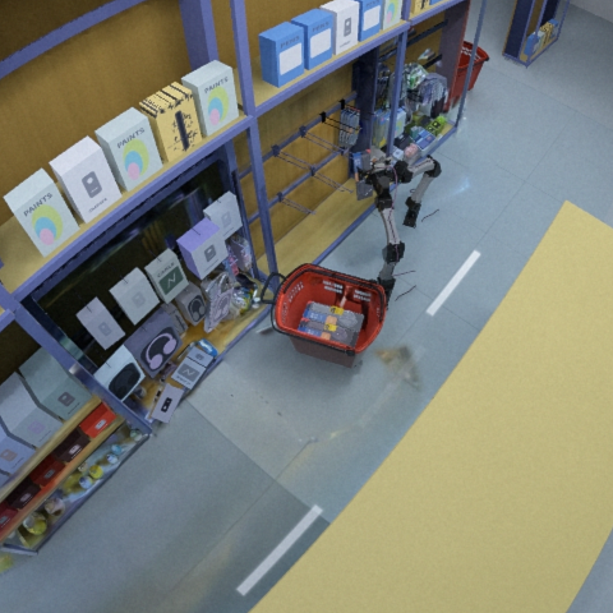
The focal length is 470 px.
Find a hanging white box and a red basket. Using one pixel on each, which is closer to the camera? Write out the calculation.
Hanging white box: at (219, 215), depth ~ 189.7 cm
Red basket: at (341, 299), depth ~ 232.4 cm
Comparison: 189.7 < 232.4
Closer to the camera: hanging white box
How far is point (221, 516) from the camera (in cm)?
184.7
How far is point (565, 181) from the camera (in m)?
3.276
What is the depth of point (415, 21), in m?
2.105
